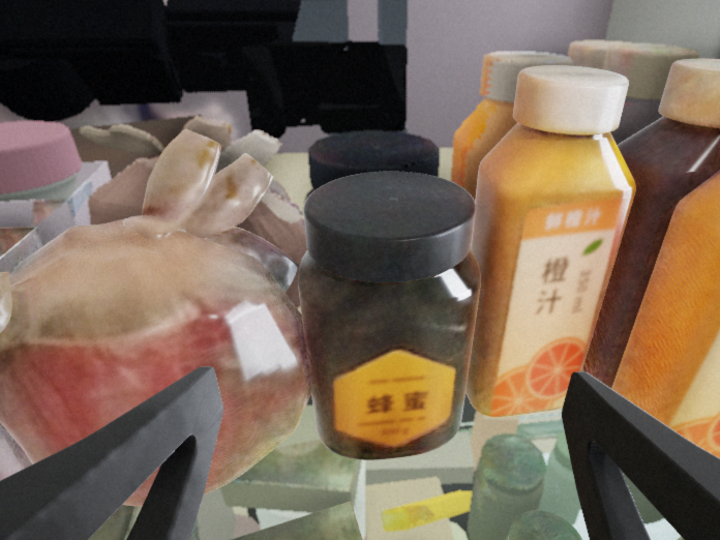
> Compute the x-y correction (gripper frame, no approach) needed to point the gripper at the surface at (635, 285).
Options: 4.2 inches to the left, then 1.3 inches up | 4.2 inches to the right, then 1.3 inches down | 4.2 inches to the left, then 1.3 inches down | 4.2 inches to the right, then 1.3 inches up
4.2 inches to the right, then 1.3 inches down
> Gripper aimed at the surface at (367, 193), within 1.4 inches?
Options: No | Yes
Yes
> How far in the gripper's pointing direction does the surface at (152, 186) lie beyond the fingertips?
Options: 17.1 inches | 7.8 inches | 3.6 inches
3.6 inches
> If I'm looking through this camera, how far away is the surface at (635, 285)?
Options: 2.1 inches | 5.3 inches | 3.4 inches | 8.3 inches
8.3 inches
